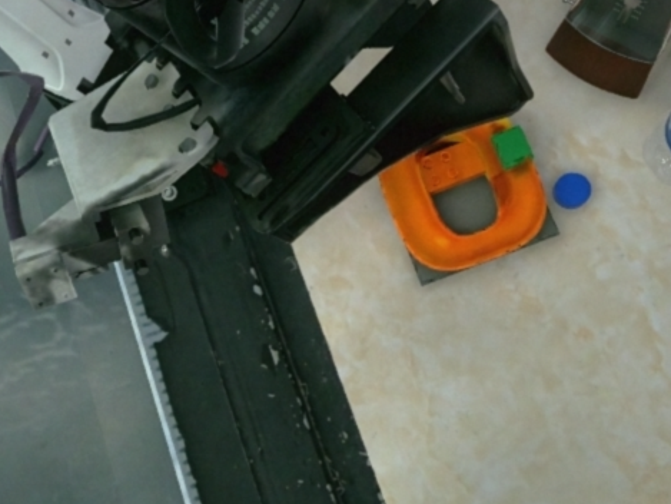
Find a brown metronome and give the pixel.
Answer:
(601, 65)

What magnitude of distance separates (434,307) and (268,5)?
0.426 m

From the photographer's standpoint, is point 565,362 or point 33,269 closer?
point 33,269

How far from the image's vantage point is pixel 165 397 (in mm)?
597

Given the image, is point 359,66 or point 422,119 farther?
point 359,66

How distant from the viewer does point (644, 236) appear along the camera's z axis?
1.831 feet

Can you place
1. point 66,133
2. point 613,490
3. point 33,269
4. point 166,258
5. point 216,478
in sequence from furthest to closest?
point 166,258 → point 216,478 → point 613,490 → point 66,133 → point 33,269

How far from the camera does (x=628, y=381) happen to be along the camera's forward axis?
1.781 feet

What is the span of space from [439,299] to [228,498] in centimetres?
25.6

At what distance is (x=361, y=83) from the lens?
0.213 m

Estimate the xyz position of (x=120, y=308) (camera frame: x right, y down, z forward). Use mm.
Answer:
(-208, 55, 624)

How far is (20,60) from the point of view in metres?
0.444

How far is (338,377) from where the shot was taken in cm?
59.1

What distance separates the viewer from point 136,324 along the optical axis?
0.621 m

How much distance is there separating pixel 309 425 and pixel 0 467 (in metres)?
0.305

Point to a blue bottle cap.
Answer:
[572, 183]

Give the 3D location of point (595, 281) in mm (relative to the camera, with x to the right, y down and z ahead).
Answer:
(222, 25, 559)

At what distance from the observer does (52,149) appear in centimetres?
66.3

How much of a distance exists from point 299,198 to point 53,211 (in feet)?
1.716
